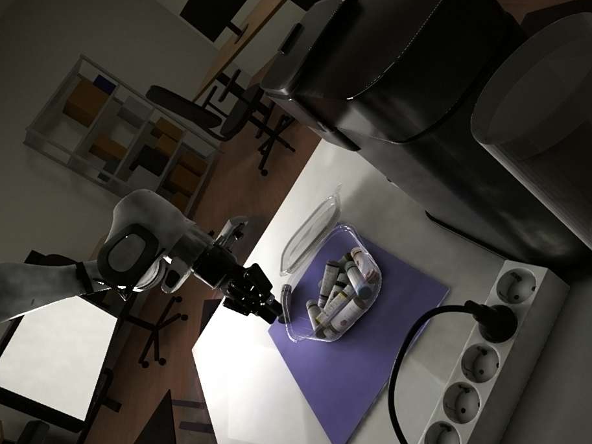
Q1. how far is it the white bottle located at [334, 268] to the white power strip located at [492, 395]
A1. around 33.5 cm

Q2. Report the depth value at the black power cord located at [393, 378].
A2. around 40.6 cm

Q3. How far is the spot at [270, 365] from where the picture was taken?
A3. around 77.0 cm

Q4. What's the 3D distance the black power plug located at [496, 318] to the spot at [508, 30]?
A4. around 24.8 cm

